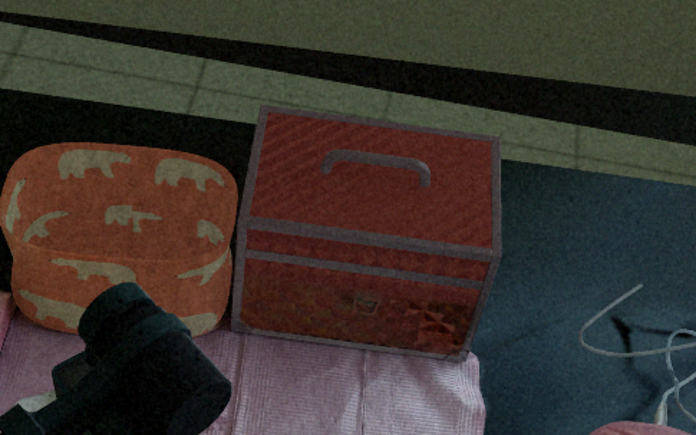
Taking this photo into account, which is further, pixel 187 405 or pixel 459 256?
pixel 459 256

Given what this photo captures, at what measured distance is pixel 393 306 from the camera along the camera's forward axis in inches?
42.07

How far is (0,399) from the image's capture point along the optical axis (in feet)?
3.402

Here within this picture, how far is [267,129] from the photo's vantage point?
3.533 ft

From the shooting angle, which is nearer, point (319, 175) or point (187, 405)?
point (187, 405)

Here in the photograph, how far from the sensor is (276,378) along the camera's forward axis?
3.567 feet

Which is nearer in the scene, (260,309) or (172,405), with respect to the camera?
(172,405)

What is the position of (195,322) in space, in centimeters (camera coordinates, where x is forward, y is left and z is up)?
(107.9, 14.2, -9.8)

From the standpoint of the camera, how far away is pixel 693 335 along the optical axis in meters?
1.173

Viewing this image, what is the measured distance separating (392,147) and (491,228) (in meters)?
0.125

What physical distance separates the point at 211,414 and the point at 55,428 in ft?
0.318

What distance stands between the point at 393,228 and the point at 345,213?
4.5cm

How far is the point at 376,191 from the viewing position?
1040 millimetres

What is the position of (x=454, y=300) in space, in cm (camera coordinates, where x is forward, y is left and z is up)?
(105.5, -9.5, -7.5)

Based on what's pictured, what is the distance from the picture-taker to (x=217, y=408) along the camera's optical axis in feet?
2.386

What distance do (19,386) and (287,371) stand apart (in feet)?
0.814

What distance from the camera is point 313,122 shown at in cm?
109.0
